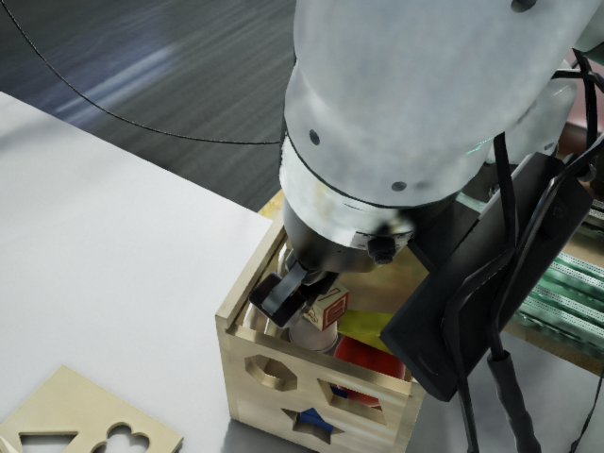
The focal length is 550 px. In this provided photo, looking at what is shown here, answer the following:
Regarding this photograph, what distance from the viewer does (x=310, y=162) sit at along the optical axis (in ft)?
0.703

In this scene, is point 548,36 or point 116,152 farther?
point 116,152

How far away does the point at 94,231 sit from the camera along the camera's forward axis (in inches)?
23.91

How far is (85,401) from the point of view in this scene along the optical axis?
45.8 centimetres

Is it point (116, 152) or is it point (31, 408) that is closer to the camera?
point (31, 408)

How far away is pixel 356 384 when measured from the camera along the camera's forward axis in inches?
13.70

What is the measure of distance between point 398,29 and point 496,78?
3.1 centimetres

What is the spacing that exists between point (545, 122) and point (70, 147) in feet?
1.874

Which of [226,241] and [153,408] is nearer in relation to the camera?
[153,408]

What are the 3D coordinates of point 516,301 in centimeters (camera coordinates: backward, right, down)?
(-25.8, 10.1, 3.5)

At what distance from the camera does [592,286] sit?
2.232 feet

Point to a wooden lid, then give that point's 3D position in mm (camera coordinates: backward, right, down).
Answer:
(91, 419), at (-447, -171, 157)

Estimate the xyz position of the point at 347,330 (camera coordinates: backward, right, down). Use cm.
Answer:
(-42.4, 3.5, 8.1)

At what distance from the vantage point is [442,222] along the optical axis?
264 millimetres

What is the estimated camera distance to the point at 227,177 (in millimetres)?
2332

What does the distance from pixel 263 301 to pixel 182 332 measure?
0.713 ft

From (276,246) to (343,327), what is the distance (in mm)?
83

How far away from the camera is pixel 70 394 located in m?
0.462
